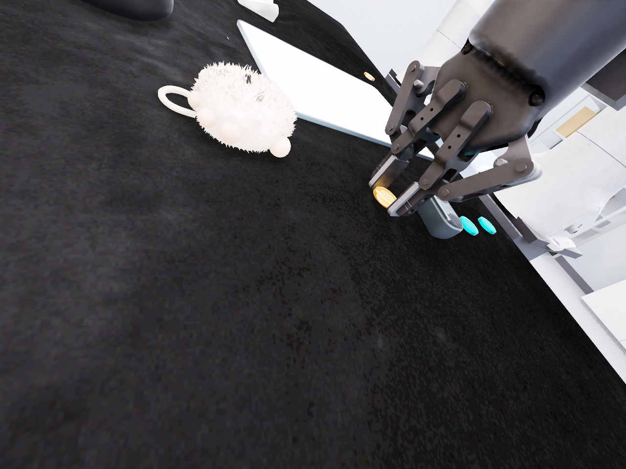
Camera distance of the plush toy at column 252, row 106?
=> 18.2 centimetres
Camera distance of the surface at column 464, row 25?
=> 65.2 centimetres
Camera distance of the orange token at column 386, row 198?
=> 25.0 centimetres
Camera distance of the surface at column 389, row 164?
=> 23.9 centimetres
Camera distance of the surface at column 329, row 117?
=> 32.3 centimetres
Camera distance of the surface at column 282, row 102?
=> 20.1 centimetres
How far is the surface at column 321, row 76 from where the picture was taken?
=> 41.3 centimetres
ok so the surface at column 282, row 42 and the surface at column 581, row 70, which one is further away from the camera in this shot
=> the surface at column 282, row 42
